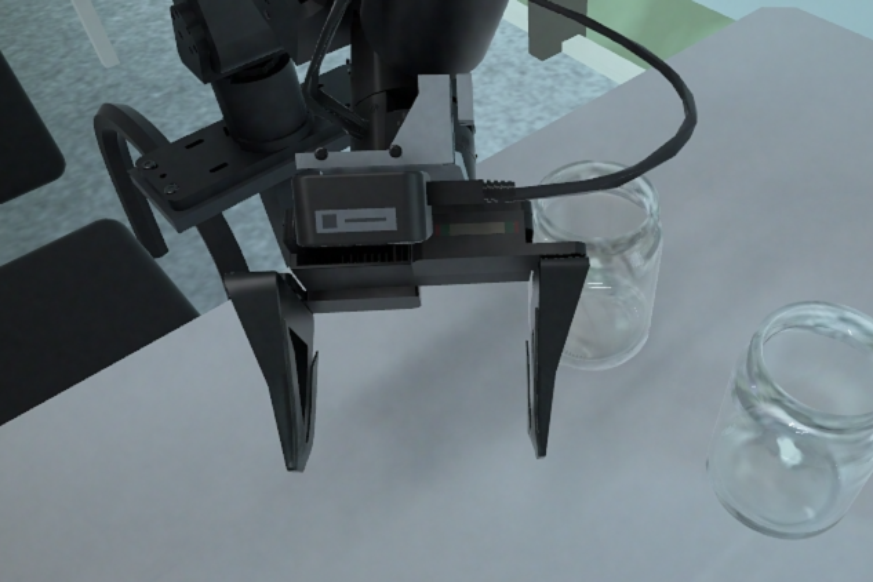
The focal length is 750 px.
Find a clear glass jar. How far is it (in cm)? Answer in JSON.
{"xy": [796, 447], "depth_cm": 33.1}
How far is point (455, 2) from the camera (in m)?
0.27
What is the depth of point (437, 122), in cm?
24.6
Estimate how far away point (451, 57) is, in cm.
30.3
